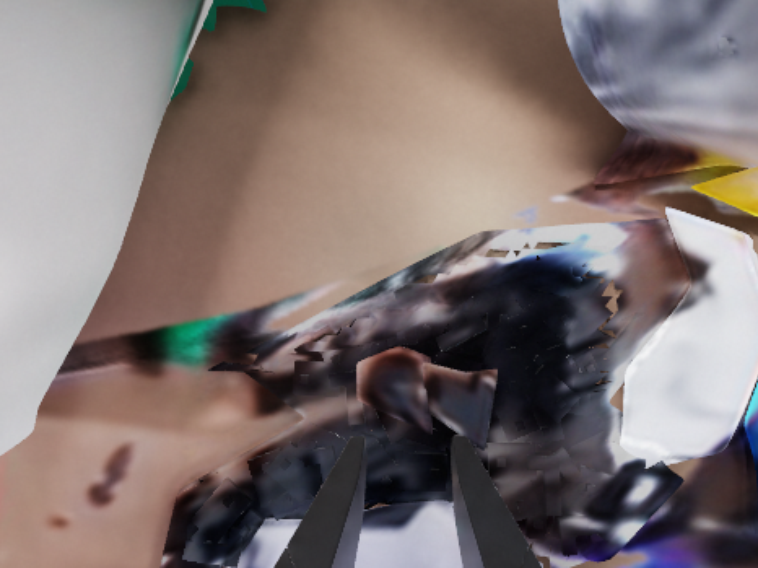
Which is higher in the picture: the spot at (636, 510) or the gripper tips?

The gripper tips.

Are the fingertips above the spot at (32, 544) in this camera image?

Yes.

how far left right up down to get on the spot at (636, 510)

Right by 3.3 inches, then down by 1.8 inches.

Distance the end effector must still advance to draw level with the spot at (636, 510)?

Roughly 0.3 inches.

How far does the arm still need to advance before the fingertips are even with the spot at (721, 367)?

Roughly 1.5 inches.

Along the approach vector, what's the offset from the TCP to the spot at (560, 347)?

Roughly 1.8 inches.

